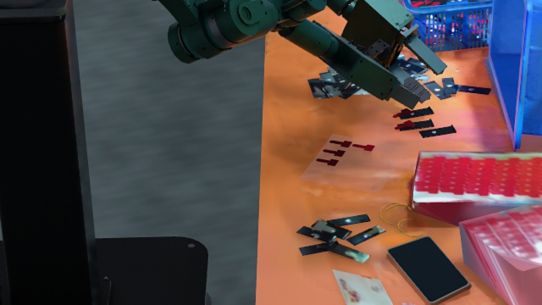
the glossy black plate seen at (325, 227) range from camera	324 cm
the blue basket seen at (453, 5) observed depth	366 cm
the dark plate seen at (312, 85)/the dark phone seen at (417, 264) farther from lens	the dark plate
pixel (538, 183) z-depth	327 cm
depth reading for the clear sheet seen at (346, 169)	339 cm
